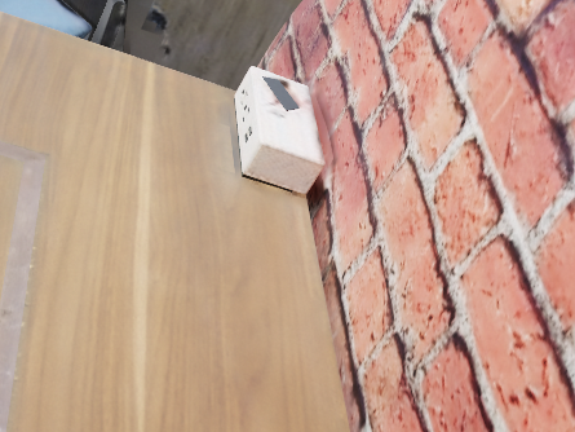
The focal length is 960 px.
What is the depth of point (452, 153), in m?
0.751
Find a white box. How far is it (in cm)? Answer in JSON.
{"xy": [278, 117], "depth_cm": 97.4}
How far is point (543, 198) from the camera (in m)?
0.617
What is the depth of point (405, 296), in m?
0.739
